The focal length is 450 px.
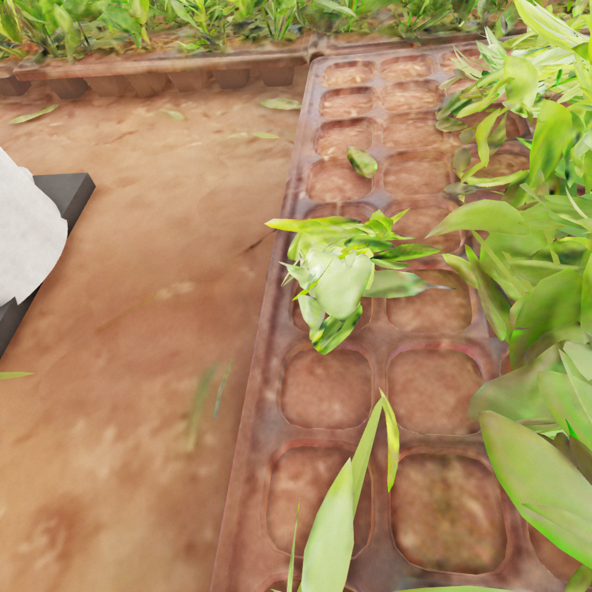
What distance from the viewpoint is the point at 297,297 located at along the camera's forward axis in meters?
0.192

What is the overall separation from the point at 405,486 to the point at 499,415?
0.211ft

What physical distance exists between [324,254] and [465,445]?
94 mm

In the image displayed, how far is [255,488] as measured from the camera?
156mm

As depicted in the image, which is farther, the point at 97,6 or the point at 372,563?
the point at 97,6

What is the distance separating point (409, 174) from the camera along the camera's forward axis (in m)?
0.248

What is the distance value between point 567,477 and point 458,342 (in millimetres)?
89

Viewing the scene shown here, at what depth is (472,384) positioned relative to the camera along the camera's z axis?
171 mm

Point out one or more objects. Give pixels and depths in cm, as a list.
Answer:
- green leafy cutting (324,262): 19.4 cm

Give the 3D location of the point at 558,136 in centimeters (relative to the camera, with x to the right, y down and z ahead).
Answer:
(11.8, -7.2, 19.9)

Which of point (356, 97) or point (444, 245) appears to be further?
point (356, 97)

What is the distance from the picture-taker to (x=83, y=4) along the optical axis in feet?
1.230

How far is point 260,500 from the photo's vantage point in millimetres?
154

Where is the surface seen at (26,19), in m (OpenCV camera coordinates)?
(-0.250, -0.257, 0.413)

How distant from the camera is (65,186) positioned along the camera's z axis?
33.4cm

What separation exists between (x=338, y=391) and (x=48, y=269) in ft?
0.701

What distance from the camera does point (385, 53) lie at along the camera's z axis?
345 millimetres

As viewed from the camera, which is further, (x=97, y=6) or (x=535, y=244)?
(x=97, y=6)
